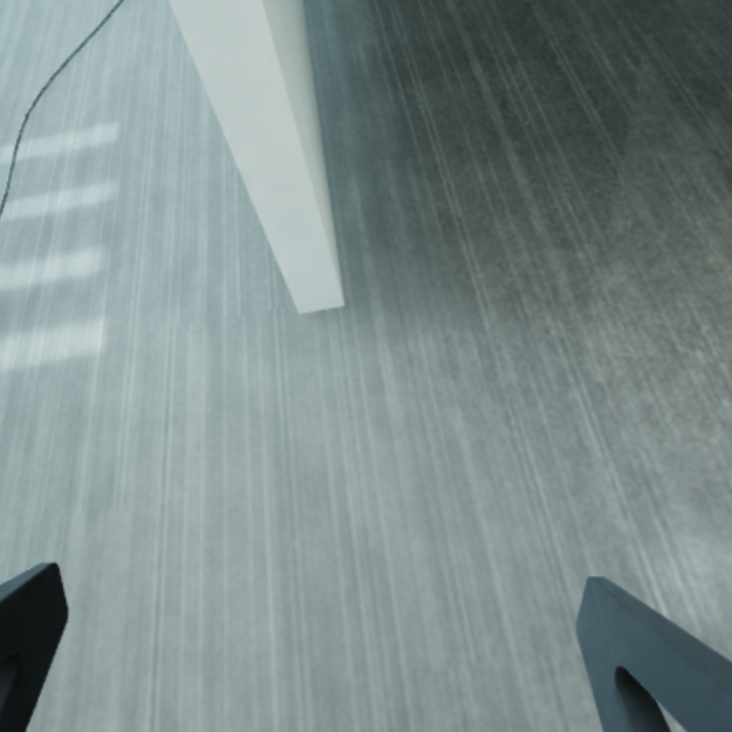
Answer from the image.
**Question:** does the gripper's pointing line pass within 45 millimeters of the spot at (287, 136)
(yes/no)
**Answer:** no

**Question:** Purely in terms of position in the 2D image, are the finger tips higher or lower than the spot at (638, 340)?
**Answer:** The finger tips are lower in the 2D image.

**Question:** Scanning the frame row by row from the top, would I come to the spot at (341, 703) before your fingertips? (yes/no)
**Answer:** No.

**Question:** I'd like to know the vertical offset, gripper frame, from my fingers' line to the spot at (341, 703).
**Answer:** In the wrist camera image, the vertical offset of the spot at (341, 703) from the gripper's pointing line is 353 millimeters down.

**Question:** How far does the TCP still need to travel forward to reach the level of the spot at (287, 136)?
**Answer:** The remaining forward travel before the fingers are even with the spot at (287, 136) is 372 millimeters.

